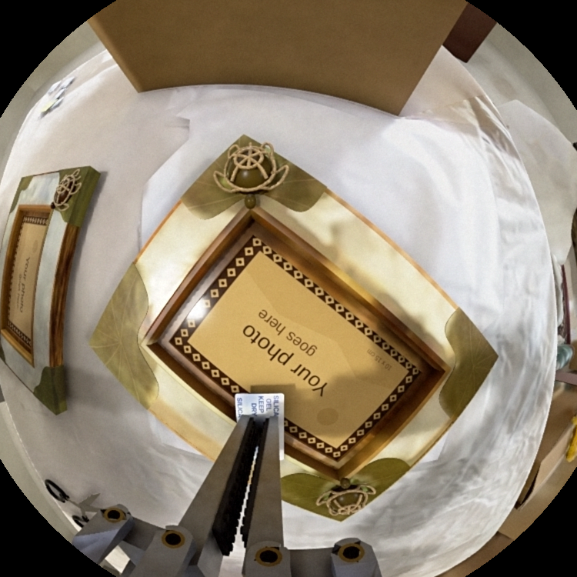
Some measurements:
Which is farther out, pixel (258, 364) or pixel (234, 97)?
pixel (234, 97)
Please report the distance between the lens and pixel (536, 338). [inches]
5.5 inches
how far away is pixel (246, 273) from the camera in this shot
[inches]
4.9 inches
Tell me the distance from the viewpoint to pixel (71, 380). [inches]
5.2 inches
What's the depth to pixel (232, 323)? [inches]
4.9 inches
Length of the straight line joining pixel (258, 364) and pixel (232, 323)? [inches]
1.0 inches
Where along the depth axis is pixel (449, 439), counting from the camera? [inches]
5.4 inches
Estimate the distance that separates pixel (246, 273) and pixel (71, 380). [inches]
7.7 inches
